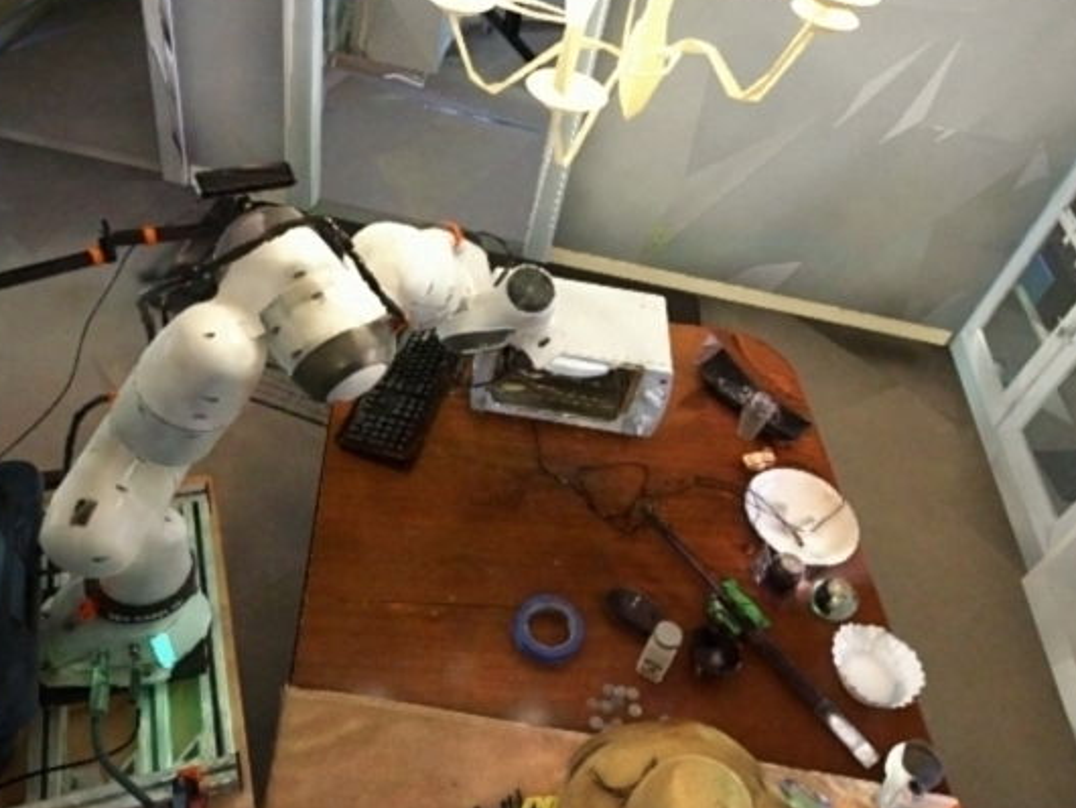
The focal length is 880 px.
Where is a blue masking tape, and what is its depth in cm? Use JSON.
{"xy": [543, 654], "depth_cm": 136.2}
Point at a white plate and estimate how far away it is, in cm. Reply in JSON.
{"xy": [804, 494], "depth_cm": 174.0}
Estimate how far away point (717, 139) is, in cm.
306.2
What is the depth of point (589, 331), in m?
1.659
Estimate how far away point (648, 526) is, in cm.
155.0
